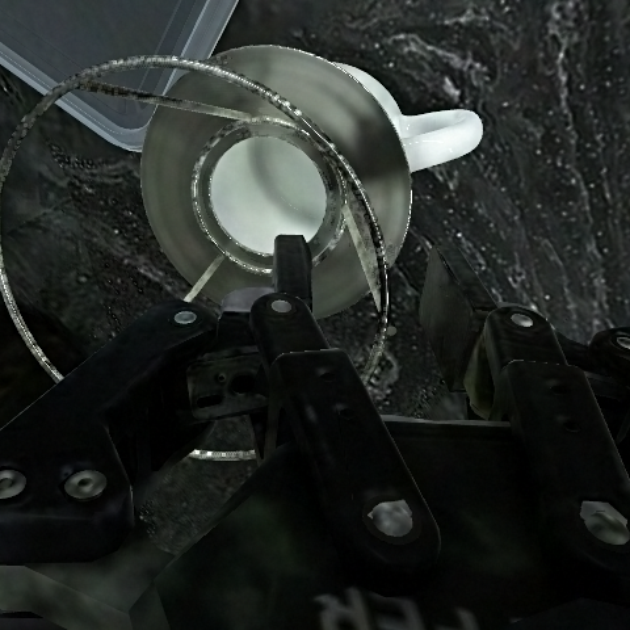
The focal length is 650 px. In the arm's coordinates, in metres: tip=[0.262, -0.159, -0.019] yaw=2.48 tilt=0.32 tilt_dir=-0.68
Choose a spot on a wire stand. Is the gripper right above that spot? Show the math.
Wire stand: pixel (272, 78)
Spot straight below the gripper: (367, 260)
Gap right in the picture ≈ -0.044 m
Gap up in the picture ≈ 0.038 m
Picture right, in the arm's axes = (cos(yaw), sin(yaw)) = (cos(2.48), sin(2.48)) = (-0.789, 0.614)
Picture up, in the arm's axes = (-sin(yaw), cos(yaw)) = (-0.614, -0.789)
Move = gap right × picture right + gap up × picture up = -0.044 × (-0.789, 0.614) + 0.038 × (-0.614, -0.789) = (0.011, -0.057) m
Target = tip + move = (0.262, -0.159) + (0.011, -0.057) = (0.273, -0.216) m
Distance to move = √(0.011² + (-0.057)²) = 0.058 m
Lined up (within 0.02 m)? 0.058 ≥ 0.02, so no
